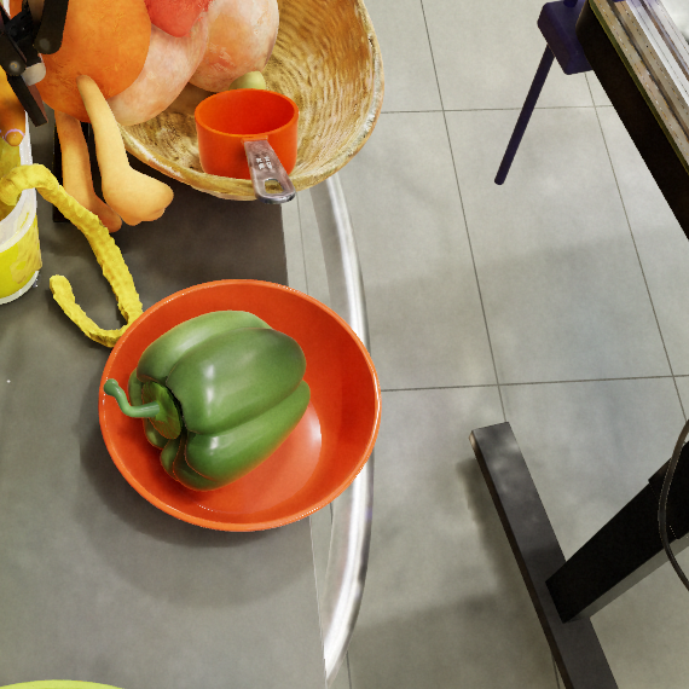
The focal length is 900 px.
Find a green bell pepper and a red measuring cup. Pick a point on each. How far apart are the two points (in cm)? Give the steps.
Green bell pepper: pixel (224, 426), depth ≈ 41.4 cm
Red measuring cup: pixel (227, 117), depth ≈ 54.4 cm
Offset in the image plane ≈ 19.2 cm
Depth offset = 54.4 − 41.4 = 13.0 cm
Straight-line distance = √(offset in the image plane² + depth offset²) = √(19.2² + 13.0²) = 23.2 cm
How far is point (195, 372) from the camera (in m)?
0.408
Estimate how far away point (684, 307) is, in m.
1.567
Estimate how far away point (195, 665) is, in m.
0.436
